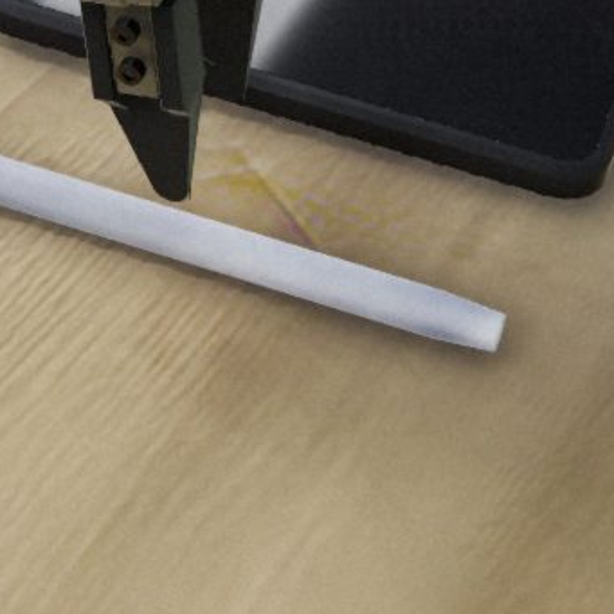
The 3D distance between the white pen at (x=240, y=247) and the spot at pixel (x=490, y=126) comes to 76 millimetres.
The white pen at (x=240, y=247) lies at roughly 605 millimetres from the camera.
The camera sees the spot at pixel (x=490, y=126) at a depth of 641 millimetres.
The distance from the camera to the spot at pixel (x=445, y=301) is 599 millimetres.
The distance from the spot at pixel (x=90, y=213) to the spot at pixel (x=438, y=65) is 101 millimetres.
